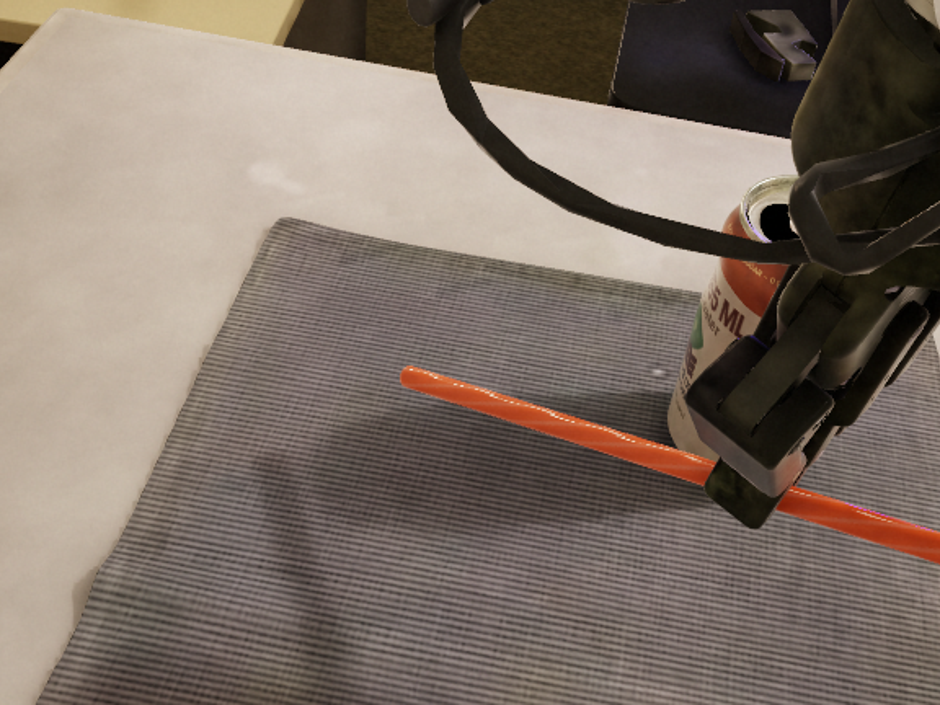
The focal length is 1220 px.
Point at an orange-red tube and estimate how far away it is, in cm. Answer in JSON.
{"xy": [565, 423], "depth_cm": 42.3}
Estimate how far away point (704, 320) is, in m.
0.473
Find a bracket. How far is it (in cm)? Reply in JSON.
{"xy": [772, 49], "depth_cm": 80.0}
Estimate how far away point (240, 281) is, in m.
0.571
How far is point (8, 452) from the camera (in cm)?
48.4
